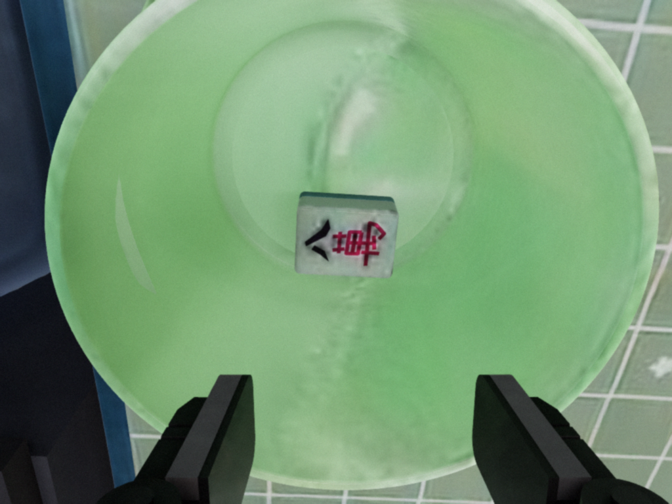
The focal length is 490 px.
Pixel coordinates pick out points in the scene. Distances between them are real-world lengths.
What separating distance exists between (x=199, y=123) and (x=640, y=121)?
14.9 cm

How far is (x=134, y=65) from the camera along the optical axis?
0.343 feet

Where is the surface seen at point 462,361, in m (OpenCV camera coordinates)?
(0.046, 0.040, 0.176)

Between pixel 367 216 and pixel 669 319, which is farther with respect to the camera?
pixel 669 319

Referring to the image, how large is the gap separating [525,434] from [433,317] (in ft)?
0.383

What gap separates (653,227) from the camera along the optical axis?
0.114 metres

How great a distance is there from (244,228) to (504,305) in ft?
0.407

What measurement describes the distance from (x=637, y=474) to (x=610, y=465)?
2.1 centimetres

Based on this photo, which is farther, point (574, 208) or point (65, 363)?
point (65, 363)

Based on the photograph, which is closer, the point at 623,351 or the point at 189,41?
the point at 189,41

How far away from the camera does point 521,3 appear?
94 millimetres

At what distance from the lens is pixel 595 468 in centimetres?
8.3

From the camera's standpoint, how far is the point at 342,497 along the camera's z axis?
0.319 metres

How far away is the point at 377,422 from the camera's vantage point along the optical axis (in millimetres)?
170

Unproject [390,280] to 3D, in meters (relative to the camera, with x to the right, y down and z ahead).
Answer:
(0.027, 0.014, 0.237)

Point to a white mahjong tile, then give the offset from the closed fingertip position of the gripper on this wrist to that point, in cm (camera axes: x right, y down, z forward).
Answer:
[340,226], offset (-0.4, -4.9, 10.0)

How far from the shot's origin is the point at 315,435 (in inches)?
6.51

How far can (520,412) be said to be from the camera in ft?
0.303
